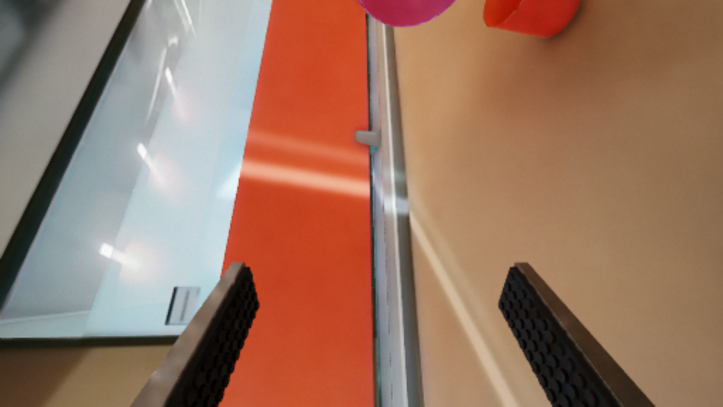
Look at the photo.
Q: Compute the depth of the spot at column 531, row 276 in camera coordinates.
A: The depth is 94 millimeters.
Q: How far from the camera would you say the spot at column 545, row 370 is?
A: Its depth is about 79 millimeters.
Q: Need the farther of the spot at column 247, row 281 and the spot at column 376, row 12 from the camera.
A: The spot at column 376, row 12, I'd say.
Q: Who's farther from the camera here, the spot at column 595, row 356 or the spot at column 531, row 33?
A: That would be the spot at column 531, row 33.
